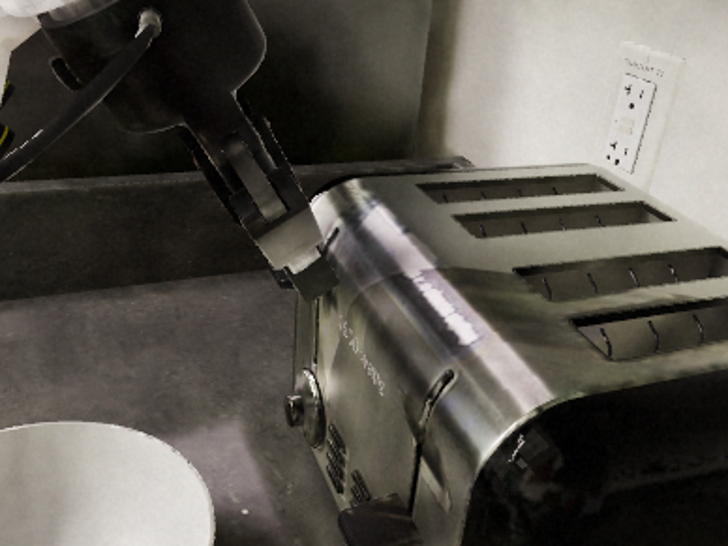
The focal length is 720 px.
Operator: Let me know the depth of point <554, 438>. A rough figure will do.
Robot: 0.25 m
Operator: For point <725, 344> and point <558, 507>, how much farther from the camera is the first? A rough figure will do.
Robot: 0.06 m
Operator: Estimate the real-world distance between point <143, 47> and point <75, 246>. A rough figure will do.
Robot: 0.45 m
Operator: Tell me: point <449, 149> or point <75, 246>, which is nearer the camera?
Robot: point <75, 246>
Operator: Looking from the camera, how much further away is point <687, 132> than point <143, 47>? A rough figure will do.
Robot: 0.28 m
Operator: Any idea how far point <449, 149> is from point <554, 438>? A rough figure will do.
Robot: 0.58 m
